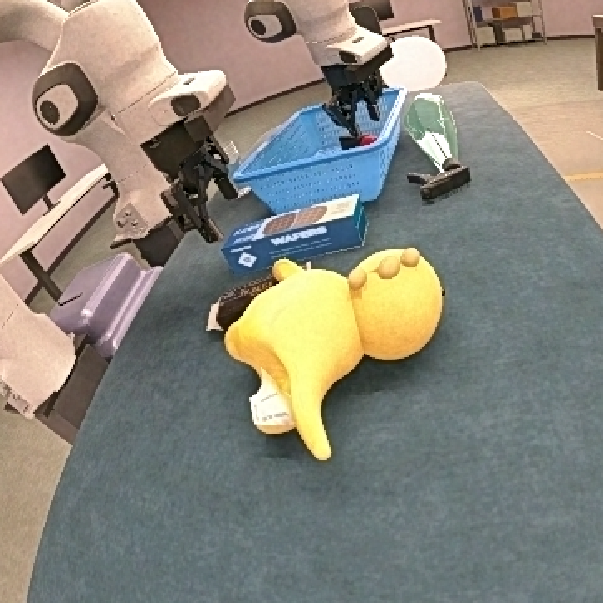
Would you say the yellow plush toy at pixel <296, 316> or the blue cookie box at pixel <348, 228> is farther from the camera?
blue cookie box
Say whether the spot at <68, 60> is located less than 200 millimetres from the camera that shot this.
no
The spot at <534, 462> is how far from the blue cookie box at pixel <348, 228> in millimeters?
349
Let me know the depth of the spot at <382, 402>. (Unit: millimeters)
313
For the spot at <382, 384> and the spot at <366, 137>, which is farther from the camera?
spot at <366, 137>
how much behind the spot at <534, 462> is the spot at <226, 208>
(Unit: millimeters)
563
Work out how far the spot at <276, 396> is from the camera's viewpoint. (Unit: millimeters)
300
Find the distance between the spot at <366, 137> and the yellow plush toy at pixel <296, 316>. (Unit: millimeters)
539
